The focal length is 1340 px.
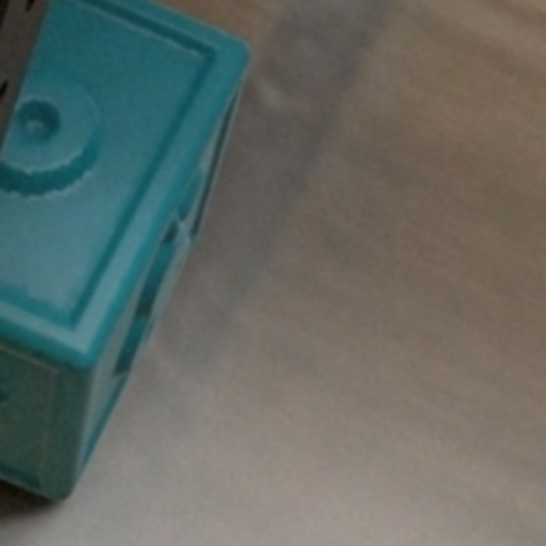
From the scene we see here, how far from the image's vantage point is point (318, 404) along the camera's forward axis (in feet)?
0.729

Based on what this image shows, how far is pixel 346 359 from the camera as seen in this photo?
22.7 cm

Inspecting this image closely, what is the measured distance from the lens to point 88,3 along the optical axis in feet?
0.599

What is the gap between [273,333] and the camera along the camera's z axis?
22.7 centimetres

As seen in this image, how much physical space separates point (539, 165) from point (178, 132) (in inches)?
3.94

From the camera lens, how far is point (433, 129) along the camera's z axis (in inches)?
9.91

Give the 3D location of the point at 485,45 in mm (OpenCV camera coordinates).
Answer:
(43, -46, 263)

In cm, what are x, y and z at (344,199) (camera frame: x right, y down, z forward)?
(1.3, -1.3, 24.1)

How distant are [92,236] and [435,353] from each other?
83 mm

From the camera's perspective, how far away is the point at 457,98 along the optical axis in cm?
25.6

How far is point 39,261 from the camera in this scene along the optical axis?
0.539 ft

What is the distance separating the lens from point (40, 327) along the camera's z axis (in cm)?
15.9

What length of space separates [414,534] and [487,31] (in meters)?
0.105

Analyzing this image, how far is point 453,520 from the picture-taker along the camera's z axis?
21.7cm

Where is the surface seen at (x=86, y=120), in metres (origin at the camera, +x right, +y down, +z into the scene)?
(-0.024, -0.019, 0.171)
